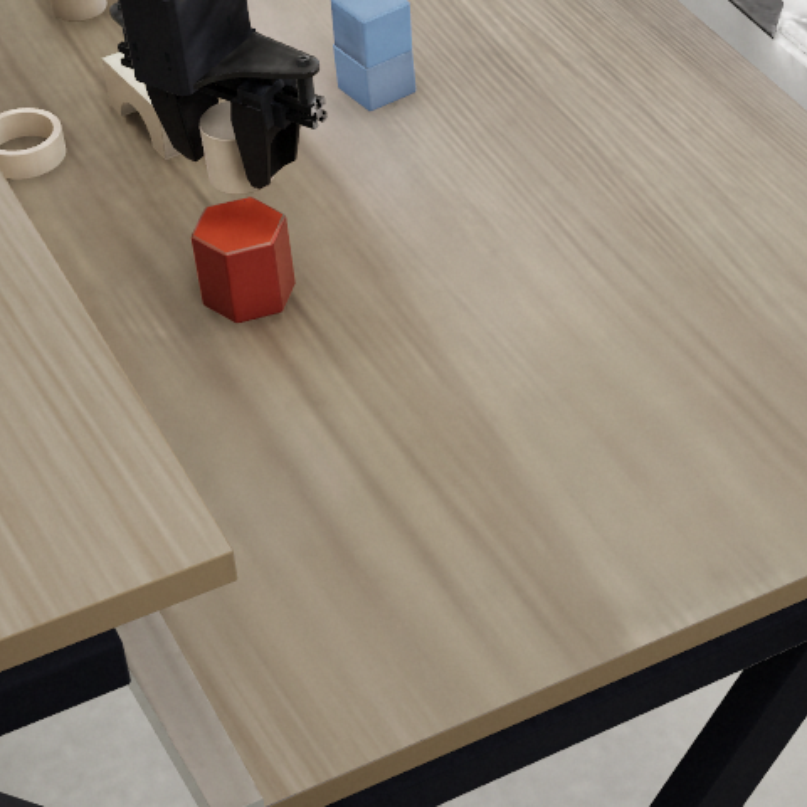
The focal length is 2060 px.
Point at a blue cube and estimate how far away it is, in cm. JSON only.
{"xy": [362, 81], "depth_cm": 102.5}
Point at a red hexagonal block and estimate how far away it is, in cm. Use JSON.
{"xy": [226, 259], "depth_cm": 88.8}
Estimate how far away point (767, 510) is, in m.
0.817
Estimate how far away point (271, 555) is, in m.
0.806
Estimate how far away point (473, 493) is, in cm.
82.9
